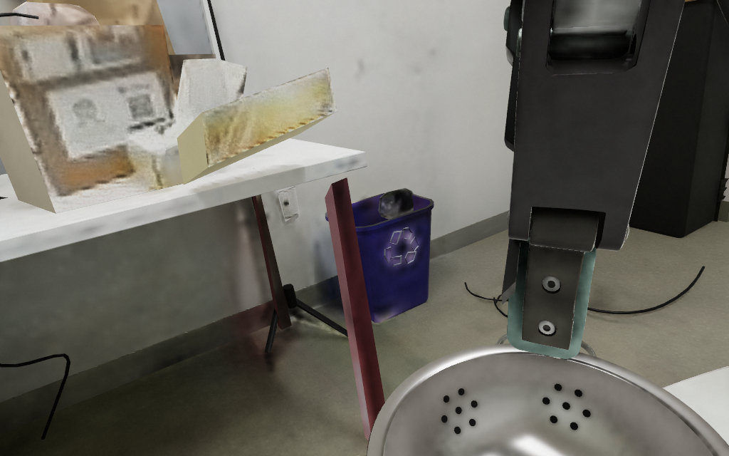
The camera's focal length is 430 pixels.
which one closer to camera, point column 71, row 362 or point column 534, row 184?
point column 534, row 184

how about point column 553, row 395, is it farther than 30 centimetres from the camera
nope

Is it point column 203, row 421 or point column 131, row 348 that's closer to the camera?
point column 203, row 421

checking depth order, point column 314, row 373 or point column 267, row 328 nearer the camera?
point column 314, row 373

how far is point column 267, row 328 from point column 203, row 421 in real life
Round it. Spell it out.
forty-six centimetres

